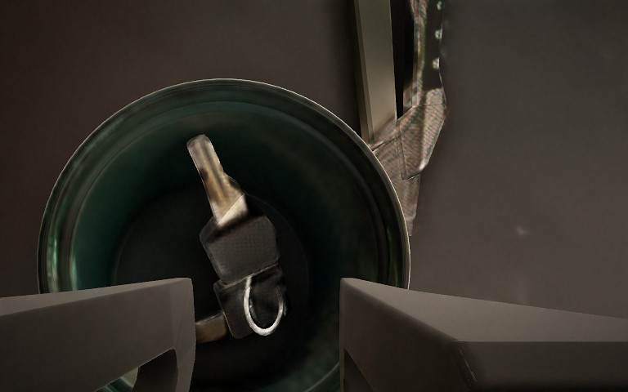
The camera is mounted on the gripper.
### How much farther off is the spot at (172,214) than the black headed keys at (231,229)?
0.027 metres

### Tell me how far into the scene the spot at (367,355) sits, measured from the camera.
0.069 metres

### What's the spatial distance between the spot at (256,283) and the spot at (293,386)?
0.037 metres

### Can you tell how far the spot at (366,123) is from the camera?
0.214 metres

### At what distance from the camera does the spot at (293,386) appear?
0.148 metres

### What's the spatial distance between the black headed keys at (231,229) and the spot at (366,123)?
0.069 metres

